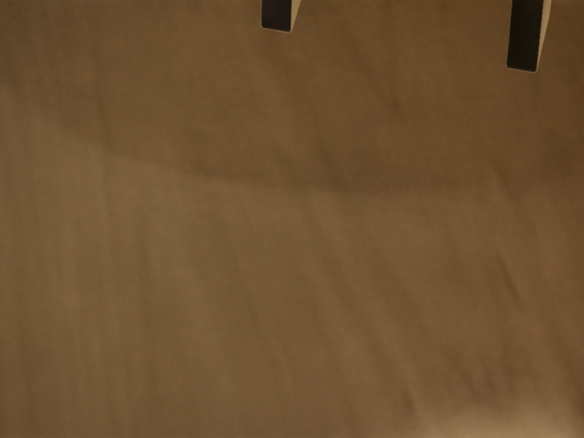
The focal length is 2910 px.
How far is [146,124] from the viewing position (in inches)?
30.03

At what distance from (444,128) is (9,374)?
14.0cm

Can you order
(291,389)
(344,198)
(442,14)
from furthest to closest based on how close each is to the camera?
(442,14) > (344,198) > (291,389)

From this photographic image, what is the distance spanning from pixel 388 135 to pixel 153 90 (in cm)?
6.4

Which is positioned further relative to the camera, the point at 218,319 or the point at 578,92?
the point at 578,92

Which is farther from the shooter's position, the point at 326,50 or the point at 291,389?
the point at 326,50

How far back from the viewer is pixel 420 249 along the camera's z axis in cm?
73.3

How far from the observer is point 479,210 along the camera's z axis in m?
0.743

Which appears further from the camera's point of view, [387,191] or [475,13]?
[475,13]

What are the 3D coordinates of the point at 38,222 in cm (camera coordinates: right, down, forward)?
(-6.4, 0.1, 73.7)

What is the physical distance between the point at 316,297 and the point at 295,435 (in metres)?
0.045

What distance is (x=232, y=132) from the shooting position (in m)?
0.761

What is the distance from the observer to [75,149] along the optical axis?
0.755 metres

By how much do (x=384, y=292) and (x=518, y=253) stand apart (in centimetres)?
3.7

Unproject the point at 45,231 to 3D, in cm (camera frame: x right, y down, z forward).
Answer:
(-6.2, 0.3, 73.4)

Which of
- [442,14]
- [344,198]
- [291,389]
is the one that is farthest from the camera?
[442,14]

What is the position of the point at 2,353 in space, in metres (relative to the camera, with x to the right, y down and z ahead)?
(-0.070, 0.033, 0.705)

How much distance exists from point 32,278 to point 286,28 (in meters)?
0.101

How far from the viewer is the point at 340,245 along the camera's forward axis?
2.406 feet

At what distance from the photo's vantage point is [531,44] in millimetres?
657

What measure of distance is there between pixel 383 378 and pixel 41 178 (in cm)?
10.9

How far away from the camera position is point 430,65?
78.1 centimetres

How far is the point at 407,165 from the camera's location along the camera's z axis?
754mm
